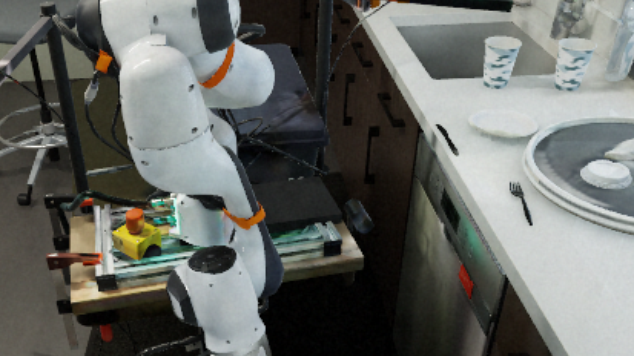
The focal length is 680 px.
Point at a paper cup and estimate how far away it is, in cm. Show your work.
Position in the image: (571, 69)
Edge pixels: (572, 90), (578, 38)
Size in pixels = sqrt((578 - 572)^2 + (90 - 38)^2) = 52 px
True size ≈ 13.2 cm
Distance from the camera = focal length * true size / size in pixels = 680 * 13.2 / 52 = 172.6 cm
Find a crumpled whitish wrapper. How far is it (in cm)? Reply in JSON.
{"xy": [627, 149], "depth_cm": 141.4}
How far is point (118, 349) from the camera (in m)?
2.28
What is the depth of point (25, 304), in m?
2.50
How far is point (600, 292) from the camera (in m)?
1.10
